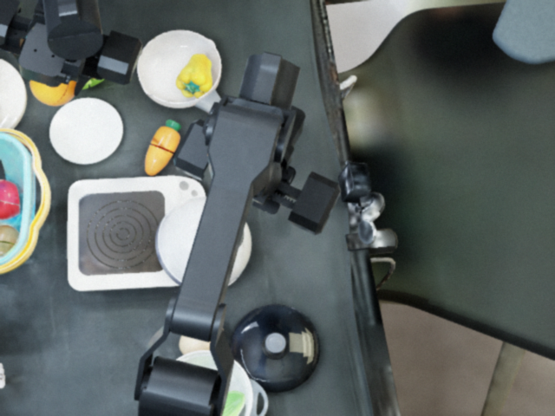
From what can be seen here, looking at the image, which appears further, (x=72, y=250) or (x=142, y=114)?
(x=142, y=114)

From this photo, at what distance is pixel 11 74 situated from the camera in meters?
1.452

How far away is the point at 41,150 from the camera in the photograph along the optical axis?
4.668ft

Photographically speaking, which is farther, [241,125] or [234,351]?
[234,351]

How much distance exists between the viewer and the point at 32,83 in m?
1.251

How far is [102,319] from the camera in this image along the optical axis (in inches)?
52.72

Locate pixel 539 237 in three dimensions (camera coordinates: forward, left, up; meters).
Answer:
(1.630, -0.416, -0.047)

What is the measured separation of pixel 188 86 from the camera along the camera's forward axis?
142.7cm

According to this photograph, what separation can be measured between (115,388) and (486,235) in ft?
2.145

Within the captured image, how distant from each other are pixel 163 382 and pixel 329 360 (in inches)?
16.69

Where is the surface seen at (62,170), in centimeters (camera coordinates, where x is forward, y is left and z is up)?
(141.3, 29.7, 5.2)

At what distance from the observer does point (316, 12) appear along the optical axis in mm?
1514

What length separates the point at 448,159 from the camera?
1.675 m

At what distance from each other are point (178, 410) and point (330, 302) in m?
0.449

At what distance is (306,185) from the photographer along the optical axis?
3.744 ft

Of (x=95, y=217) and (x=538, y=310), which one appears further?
(x=538, y=310)

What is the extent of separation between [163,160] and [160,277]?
0.168m
